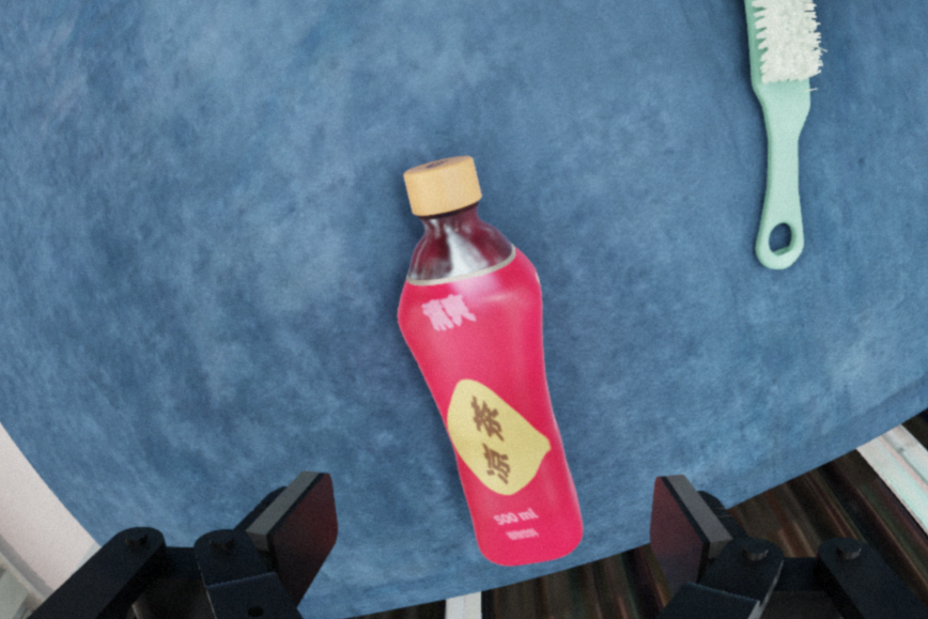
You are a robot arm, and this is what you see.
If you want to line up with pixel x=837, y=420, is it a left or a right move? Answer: My answer: right.
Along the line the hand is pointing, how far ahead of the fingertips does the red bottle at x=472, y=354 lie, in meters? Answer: 0.080 meters from the fingertips.
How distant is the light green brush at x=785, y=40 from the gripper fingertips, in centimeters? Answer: approx 22.5 centimeters
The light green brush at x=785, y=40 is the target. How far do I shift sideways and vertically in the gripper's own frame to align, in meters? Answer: Move 0.131 meters right and 0.167 meters up.
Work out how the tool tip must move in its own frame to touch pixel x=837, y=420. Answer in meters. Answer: Go 0.242 meters right, 0.051 meters down and 0.179 meters forward.
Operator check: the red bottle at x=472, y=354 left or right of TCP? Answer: Looks like left.
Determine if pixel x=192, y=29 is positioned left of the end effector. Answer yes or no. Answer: yes
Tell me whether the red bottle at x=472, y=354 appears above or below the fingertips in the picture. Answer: The red bottle at x=472, y=354 appears above the fingertips in the picture.
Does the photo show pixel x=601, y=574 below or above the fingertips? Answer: Pixel x=601, y=574 appears below the fingertips in the photo.
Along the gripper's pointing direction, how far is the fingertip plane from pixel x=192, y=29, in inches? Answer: Roughly 3.3 inches ahead of the tips.
